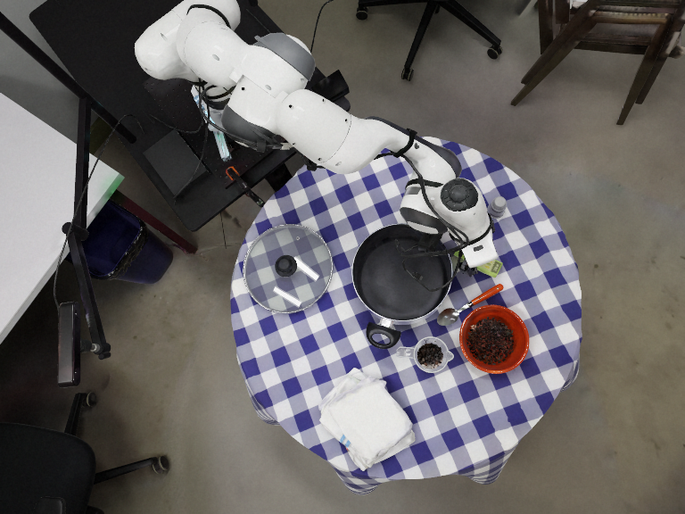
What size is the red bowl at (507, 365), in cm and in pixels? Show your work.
True span: about 16.5 cm
Edge pixels: (459, 339), (529, 339)
Span in pixels = 529 - 459 = 70 px
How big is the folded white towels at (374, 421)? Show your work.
True span: about 16.5 cm
Edge pixels: (351, 388), (391, 446)
Span in pixels = sqrt((391 - 351)^2 + (446 - 388)^2) = 70 px
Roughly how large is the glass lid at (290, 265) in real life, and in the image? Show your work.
True span: about 24.8 cm
Edge pixels: (255, 301), (320, 236)
Span in pixels = sqrt((320 - 255)^2 + (301 - 236)^2) = 92 px
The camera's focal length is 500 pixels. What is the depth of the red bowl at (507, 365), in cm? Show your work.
Depth = focal length * true span / span in pixels = 500 * 16.5 / 70 = 117.9 cm
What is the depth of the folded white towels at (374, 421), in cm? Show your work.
Depth = focal length * true span / span in pixels = 500 * 16.5 / 70 = 117.9 cm
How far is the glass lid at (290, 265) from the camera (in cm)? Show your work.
Depth = focal length * true span / span in pixels = 500 * 24.8 / 92 = 134.8 cm
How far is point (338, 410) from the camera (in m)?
1.238
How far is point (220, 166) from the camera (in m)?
1.456
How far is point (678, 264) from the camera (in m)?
1.978
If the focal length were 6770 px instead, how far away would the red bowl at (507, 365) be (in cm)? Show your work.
Depth = focal length * true span / span in pixels = 6770 * 16.5 / 70 = 1595.8 cm
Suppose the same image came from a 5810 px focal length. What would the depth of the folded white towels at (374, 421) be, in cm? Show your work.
Depth = focal length * true span / span in pixels = 5810 * 16.5 / 70 = 1369.5 cm
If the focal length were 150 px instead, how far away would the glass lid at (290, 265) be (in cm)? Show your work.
Depth = focal length * true span / span in pixels = 150 * 24.8 / 92 = 40.4 cm
